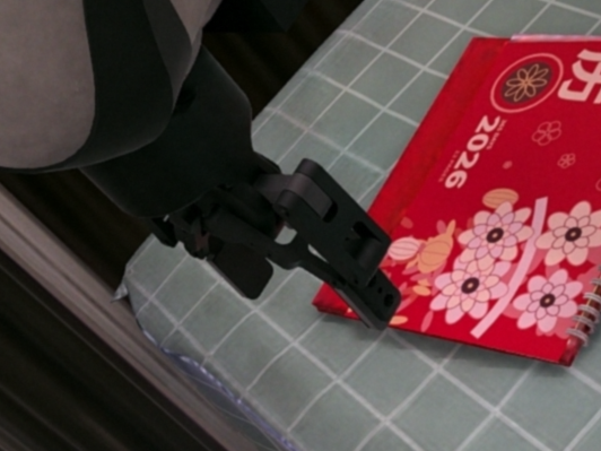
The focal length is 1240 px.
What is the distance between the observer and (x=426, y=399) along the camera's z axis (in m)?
0.649

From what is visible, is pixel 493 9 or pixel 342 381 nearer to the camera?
pixel 342 381

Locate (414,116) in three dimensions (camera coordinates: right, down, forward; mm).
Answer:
(74, -71, 803)

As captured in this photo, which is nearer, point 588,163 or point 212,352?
point 588,163

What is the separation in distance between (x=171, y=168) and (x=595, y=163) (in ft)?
0.885

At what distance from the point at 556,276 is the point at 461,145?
5.18 inches

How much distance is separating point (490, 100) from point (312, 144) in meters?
0.145

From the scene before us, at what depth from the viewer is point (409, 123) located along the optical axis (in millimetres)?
801

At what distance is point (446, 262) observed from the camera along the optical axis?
68.5cm

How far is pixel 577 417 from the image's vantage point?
59.0cm

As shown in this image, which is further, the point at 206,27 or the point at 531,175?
the point at 531,175

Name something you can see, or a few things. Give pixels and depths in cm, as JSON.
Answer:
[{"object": "red spiral calendar", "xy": [482, 183], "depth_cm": 70.9}]

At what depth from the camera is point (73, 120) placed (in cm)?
34.0

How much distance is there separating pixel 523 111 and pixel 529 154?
0.120 ft

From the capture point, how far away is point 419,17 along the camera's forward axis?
0.870 m

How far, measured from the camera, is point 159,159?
0.504 metres

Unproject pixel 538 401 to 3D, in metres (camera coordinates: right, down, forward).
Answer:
(0.117, 0.087, 0.608)

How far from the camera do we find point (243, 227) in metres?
0.545
